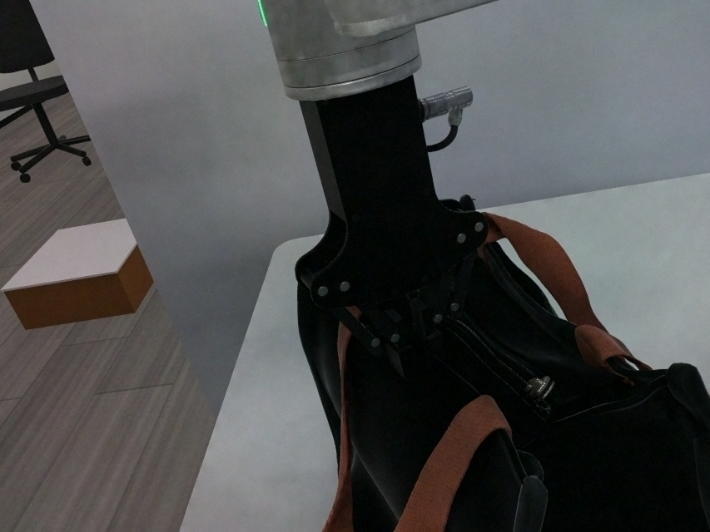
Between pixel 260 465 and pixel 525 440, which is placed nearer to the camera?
pixel 525 440

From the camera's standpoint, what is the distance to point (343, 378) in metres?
0.36

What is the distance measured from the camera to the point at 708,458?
0.27m

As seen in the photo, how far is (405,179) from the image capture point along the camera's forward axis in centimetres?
27.9

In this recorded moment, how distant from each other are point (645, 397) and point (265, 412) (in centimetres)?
39.4

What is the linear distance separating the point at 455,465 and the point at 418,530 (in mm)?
48

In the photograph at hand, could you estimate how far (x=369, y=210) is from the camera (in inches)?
10.94

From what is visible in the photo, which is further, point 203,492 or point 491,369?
point 203,492

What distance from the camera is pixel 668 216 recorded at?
73.4 centimetres

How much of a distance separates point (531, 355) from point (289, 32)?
0.18 m

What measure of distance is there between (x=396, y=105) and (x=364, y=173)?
31 millimetres

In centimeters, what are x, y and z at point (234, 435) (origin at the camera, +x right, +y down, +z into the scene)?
(-10.5, 14.8, 57.4)

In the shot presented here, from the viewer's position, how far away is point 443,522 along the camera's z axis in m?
0.29

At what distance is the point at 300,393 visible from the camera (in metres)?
0.60

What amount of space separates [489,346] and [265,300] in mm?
466

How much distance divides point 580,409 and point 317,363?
16.8 cm

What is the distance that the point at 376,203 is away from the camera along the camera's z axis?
10.95 inches

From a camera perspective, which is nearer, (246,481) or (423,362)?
(423,362)

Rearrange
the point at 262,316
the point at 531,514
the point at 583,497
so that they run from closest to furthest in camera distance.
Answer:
1. the point at 531,514
2. the point at 583,497
3. the point at 262,316

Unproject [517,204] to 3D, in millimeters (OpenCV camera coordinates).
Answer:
(210, -79, 836)

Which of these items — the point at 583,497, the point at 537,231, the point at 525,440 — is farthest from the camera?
the point at 537,231

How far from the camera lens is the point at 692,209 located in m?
0.73

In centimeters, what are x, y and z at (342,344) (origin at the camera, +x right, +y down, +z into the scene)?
(-0.7, 4.3, 36.1)
